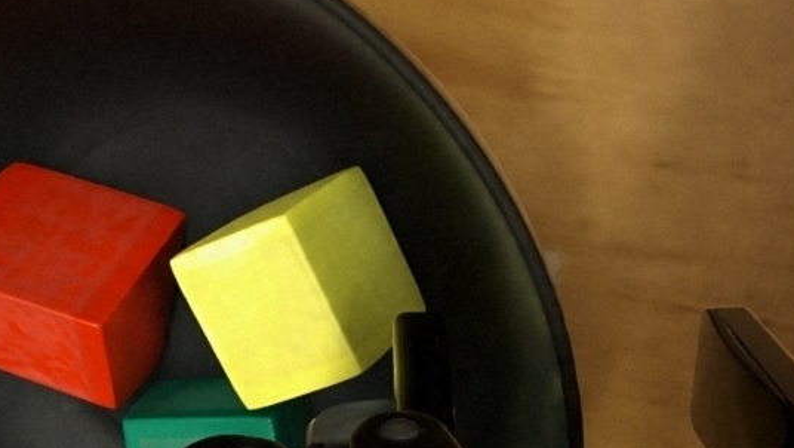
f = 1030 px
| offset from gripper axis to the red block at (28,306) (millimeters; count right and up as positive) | [-95, +0] |
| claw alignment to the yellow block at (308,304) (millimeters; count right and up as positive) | [-44, +1] |
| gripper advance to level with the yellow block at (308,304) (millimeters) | 24 |
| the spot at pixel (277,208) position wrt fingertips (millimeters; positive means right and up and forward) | [-49, +15, +36] |
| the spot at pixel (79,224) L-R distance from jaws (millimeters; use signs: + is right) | -91 |
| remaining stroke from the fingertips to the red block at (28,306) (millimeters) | 27 |
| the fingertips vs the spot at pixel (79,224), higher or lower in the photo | lower |
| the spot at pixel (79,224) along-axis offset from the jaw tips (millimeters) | 51 |
